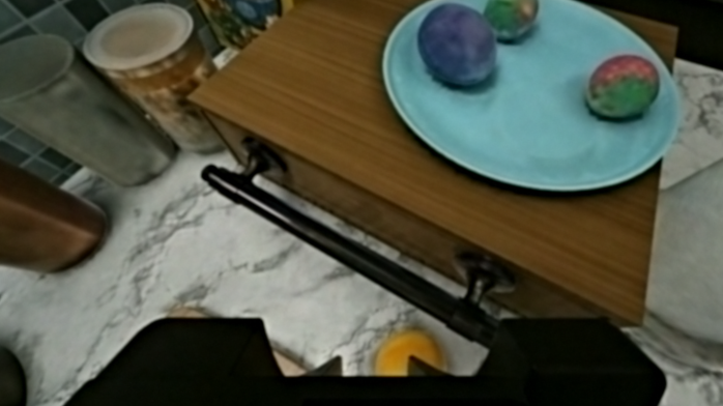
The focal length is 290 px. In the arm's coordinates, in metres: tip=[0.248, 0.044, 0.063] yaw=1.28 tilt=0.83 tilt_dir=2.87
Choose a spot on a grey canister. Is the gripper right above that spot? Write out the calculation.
Grey canister: at (100, 132)
Where the gripper would land: (376, 353)
Error right in the image ≈ -0.277 m
Error up in the image ≈ 0.196 m
Image right, in the arm's axes = (cos(yaw), sin(yaw)) = (cos(1.28), sin(1.28)) = (0.287, 0.958)
Image up, in the arm's axes = (-sin(yaw), cos(yaw)) = (-0.958, 0.287)
Move = error right * image right + error up * image up = -0.277 * (0.287, 0.958) + 0.196 * (-0.958, 0.287) = (-0.267, -0.209) m
New position = tip + move = (0.248, 0.044) + (-0.267, -0.209) = (-0.019, -0.165) m
Distance to move = sqrt((-0.267)^2 + (-0.209)^2) = 0.339 m
Lined up (within 0.02 m)? 0.339 >= 0.02, so no
